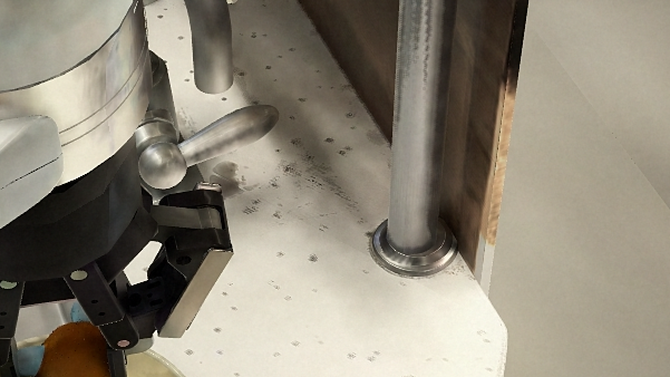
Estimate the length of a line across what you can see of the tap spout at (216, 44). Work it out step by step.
Real size ≈ 1.8 cm
Endpoints: (192, 48), (231, 43)
Apparent size = √((231 - 192)² + (48 - 43)²) = 39 px
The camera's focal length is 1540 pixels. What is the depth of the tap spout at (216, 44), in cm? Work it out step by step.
Distance = focal length · real size / apparent size = 1540 · 1.8 / 39 = 71.1 cm
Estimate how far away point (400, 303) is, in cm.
77.3
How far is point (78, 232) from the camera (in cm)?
49.1
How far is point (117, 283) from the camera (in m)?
0.57
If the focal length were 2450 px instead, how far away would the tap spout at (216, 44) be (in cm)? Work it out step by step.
Distance = focal length · real size / apparent size = 2450 · 1.8 / 39 = 113.1 cm
